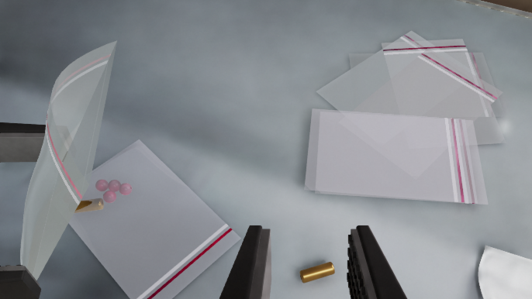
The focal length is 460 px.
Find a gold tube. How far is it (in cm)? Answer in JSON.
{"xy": [313, 273], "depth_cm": 26.1}
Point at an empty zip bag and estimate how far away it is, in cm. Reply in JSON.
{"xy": [338, 159], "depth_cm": 30.7}
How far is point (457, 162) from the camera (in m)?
0.306
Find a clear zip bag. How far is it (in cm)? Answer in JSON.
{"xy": [46, 222], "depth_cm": 17.7}
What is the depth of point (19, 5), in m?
0.415
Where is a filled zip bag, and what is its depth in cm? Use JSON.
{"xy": [134, 186], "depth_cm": 29.4}
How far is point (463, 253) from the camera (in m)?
0.275
